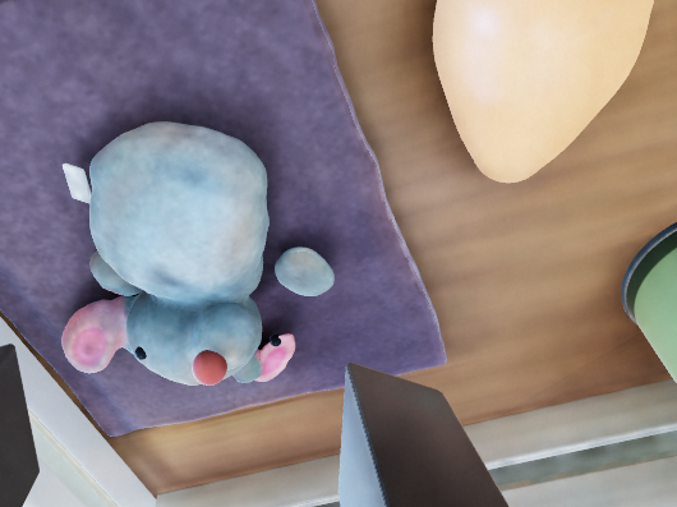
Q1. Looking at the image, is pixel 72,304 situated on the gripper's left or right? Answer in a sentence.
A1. With the gripper as reference, pixel 72,304 sits to the left.

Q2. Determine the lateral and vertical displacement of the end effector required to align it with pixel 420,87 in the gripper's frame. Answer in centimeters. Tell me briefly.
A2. Shift 4.4 cm to the right and 3.4 cm up.

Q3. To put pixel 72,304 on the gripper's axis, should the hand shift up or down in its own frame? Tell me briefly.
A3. Move the gripper down.

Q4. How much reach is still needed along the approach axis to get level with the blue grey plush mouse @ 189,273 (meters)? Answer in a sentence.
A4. In the gripper's forward direction, the gap from the tips to the blue grey plush mouse @ 189,273 measures 0.035 m.

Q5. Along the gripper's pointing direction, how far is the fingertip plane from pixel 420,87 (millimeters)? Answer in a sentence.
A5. In the pointing direction, the distance still to close between the jaws and pixel 420,87 is 58 mm.

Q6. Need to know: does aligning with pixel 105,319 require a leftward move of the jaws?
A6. yes

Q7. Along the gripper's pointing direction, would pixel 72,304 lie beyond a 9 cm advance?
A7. no

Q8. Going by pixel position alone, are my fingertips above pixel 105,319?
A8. No.

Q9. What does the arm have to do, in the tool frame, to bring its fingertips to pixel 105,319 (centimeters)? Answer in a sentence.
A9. It's 2.5 cm to the left, 1.8 cm down and 4.9 cm forward.

